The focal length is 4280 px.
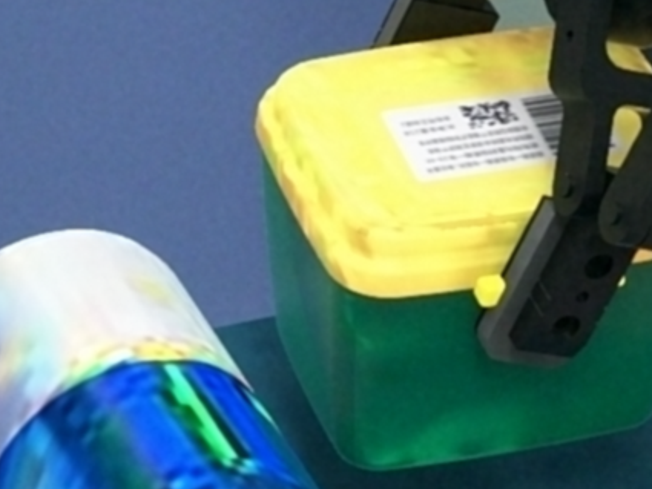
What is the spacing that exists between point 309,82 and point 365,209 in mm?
45

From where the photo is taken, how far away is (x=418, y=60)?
926mm

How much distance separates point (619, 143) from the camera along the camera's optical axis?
907 millimetres

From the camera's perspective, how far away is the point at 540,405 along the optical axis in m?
0.92

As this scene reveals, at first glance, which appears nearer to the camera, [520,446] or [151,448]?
[151,448]

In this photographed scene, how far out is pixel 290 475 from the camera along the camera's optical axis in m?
0.87

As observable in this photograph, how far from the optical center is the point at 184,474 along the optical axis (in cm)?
86.0

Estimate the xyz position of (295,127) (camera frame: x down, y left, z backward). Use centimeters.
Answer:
(-2.5, 0.6, -90.3)

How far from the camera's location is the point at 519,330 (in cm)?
88.3

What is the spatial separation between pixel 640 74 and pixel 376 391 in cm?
9.2

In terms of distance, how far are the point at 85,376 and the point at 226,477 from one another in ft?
0.14

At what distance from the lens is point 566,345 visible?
0.88 m

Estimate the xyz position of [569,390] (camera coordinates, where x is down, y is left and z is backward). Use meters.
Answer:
(0.031, -0.052, -0.919)

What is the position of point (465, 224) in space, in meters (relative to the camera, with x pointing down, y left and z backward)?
(-0.004, -0.029, -0.880)

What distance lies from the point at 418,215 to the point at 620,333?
58mm

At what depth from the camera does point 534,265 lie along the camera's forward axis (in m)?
0.88

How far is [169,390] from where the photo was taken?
88.1 centimetres
